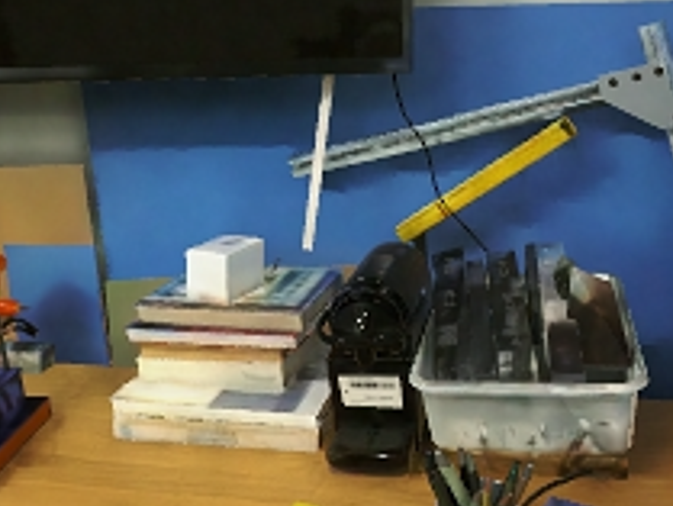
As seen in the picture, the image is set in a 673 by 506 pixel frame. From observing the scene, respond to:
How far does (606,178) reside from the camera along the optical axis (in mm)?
1258

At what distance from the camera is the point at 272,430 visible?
98.9 cm

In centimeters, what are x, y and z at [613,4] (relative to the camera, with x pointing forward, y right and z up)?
(116.5, 45.7, 40.5)

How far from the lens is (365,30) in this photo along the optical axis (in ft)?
3.64

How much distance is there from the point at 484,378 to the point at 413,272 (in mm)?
186

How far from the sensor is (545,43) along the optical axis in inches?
47.84

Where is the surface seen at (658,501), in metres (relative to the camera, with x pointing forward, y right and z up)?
(0.833, 0.365, -0.273)

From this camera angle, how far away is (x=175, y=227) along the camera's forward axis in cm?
152.7

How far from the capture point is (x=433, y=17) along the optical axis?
125.4 centimetres

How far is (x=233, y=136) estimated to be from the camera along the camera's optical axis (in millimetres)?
1430

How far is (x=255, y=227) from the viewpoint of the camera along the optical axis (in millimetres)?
1477
